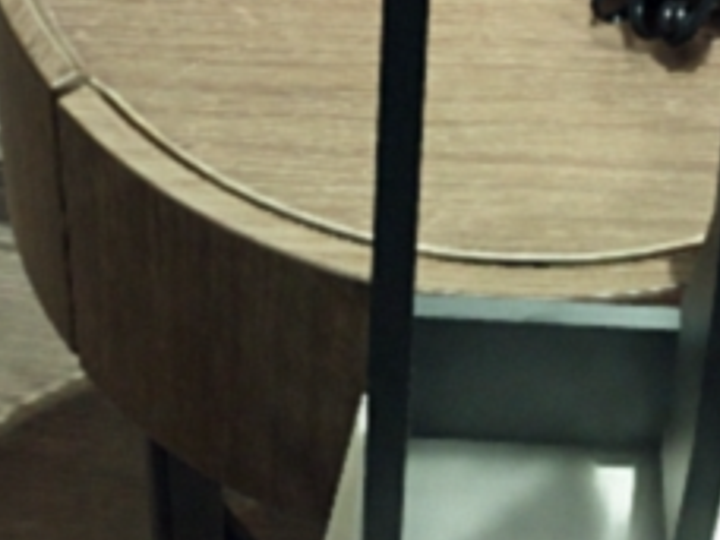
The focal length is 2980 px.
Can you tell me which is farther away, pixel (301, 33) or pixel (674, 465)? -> Pixel (301, 33).
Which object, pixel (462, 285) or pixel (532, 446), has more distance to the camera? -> Pixel (462, 285).
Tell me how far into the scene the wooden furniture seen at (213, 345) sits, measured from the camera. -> About 41.7 inches.
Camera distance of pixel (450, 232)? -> About 39.9 inches.
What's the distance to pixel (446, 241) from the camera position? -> About 39.8 inches.
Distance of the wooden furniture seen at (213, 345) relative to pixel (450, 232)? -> About 4.0 inches.
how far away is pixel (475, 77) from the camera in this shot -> About 41.8 inches.
